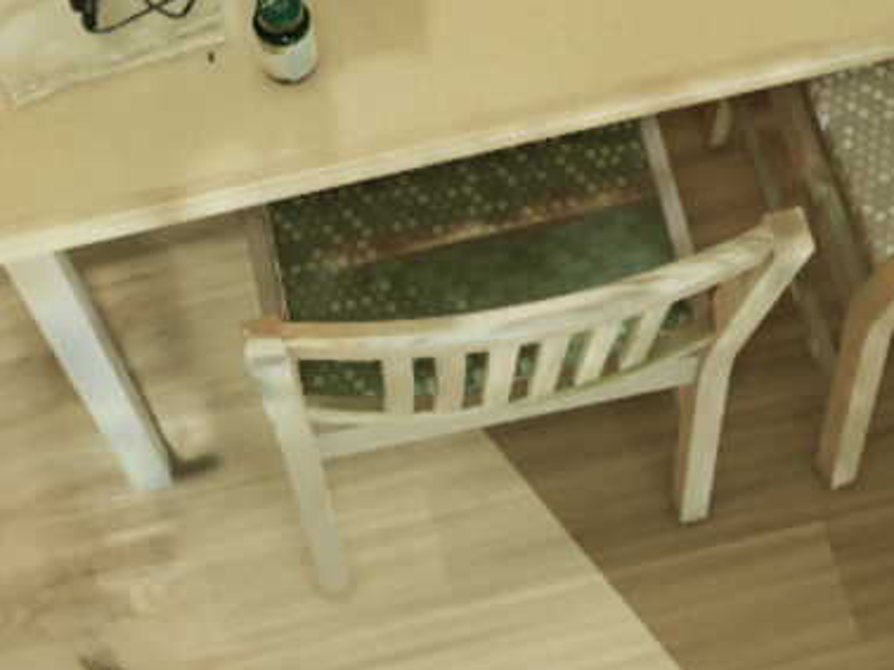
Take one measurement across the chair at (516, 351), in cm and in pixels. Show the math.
True size ≈ 46.7 cm
Edge pixels: (265, 410), (782, 291)
Apparent size = sqrt((782 - 265)^2 + (410 - 291)^2) = 531 px
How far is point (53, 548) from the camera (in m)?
2.482
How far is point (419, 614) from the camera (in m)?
2.433
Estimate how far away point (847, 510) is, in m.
2.466
